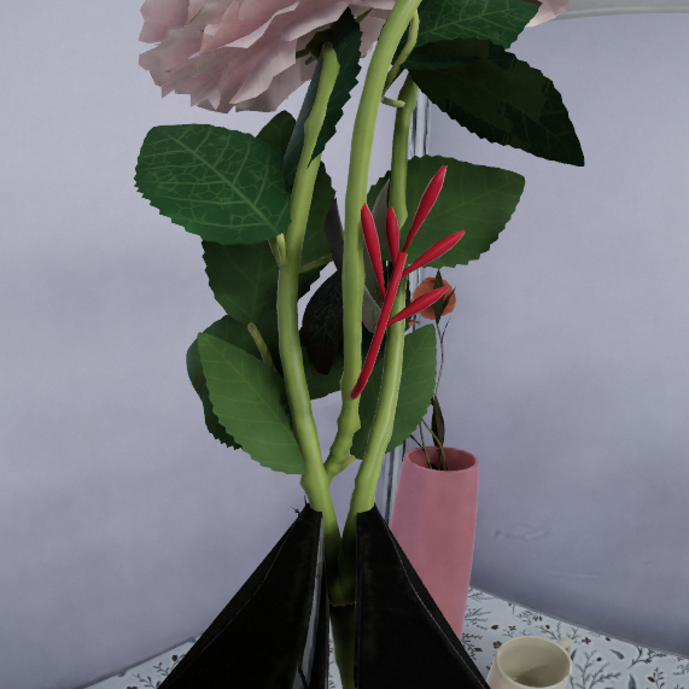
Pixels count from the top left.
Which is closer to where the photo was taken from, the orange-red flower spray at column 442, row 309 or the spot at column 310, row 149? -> Should be the spot at column 310, row 149.
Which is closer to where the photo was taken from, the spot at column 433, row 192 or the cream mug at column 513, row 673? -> Should be the spot at column 433, row 192.
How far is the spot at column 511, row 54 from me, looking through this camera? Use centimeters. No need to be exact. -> Approximately 8 cm.
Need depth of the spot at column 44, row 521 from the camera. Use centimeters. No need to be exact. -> It's roughly 36 cm from the lens.
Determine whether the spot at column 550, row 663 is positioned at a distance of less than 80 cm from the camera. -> Yes.
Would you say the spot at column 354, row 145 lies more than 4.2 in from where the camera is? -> No.
